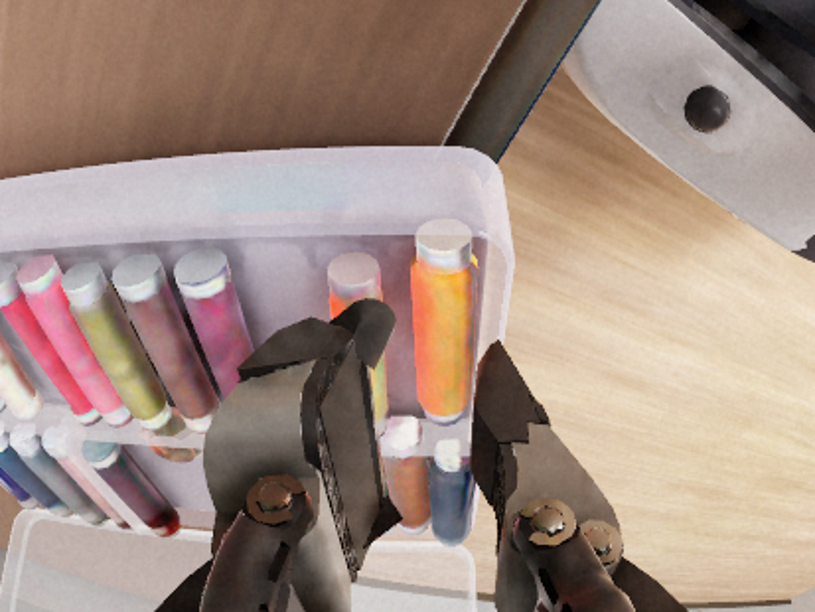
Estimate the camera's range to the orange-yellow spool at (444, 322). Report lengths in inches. 5 in
